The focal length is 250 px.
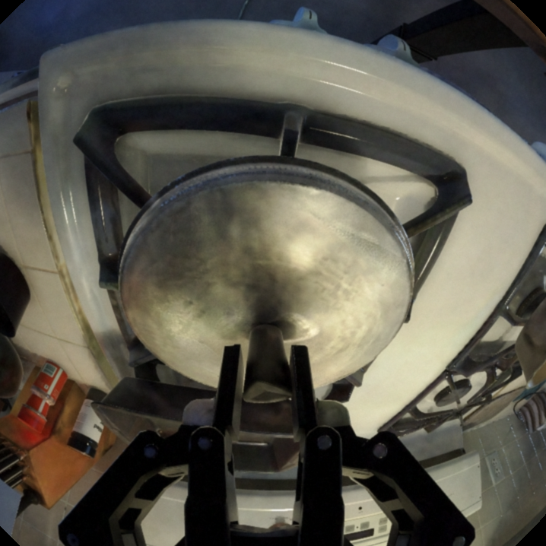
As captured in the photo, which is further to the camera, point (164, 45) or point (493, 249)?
point (493, 249)

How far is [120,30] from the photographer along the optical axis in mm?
74

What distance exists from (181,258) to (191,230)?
1.3cm

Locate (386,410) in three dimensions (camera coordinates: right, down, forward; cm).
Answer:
(18.9, 22.6, 34.6)

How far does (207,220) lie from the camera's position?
0.09 m

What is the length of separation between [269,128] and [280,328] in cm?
10.4

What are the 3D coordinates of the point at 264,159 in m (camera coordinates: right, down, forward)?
(-0.003, -0.040, 0.082)

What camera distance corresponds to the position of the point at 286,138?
4.02 inches

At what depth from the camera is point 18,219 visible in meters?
0.14

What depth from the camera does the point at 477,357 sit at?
270 millimetres

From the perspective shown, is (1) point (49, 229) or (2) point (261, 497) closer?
(1) point (49, 229)

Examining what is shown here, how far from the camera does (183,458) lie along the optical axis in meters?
0.06

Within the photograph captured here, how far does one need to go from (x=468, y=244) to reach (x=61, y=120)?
319mm

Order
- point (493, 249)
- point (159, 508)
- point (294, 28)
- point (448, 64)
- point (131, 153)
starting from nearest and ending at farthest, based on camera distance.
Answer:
point (294, 28) → point (131, 153) → point (493, 249) → point (159, 508) → point (448, 64)

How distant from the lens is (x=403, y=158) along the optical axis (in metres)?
0.13

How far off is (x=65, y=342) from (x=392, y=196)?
0.39 meters

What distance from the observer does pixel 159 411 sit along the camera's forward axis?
185 mm
